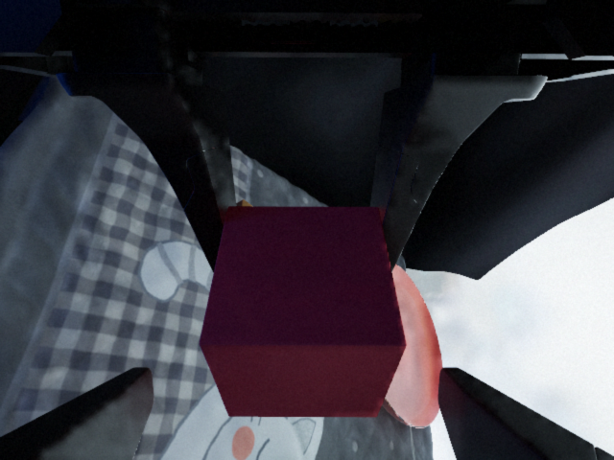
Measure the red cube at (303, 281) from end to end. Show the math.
Real size ≈ 6.8 cm
Opposite edges: (303, 207), (303, 416)
Size in pixels = 416 − 207 = 209 px
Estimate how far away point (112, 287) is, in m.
0.233
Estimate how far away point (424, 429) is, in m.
0.457
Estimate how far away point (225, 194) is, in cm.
12.6
